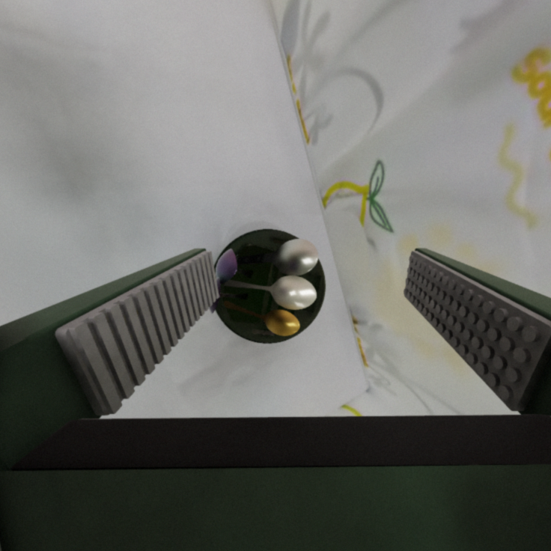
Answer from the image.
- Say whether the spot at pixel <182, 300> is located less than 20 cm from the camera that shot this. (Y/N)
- Y
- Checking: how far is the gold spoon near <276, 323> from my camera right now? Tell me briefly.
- Approximately 25.5 cm.
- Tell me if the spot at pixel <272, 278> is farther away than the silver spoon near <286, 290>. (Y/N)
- Y
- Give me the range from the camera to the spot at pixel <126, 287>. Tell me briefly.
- About 6.8 cm from the camera.
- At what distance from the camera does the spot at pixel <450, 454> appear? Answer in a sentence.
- It's 1.7 cm away.
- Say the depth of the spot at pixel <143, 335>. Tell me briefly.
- Maybe 6.6 cm.
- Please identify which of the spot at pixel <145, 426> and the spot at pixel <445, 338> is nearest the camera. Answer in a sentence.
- The spot at pixel <145, 426> is closer to the camera.
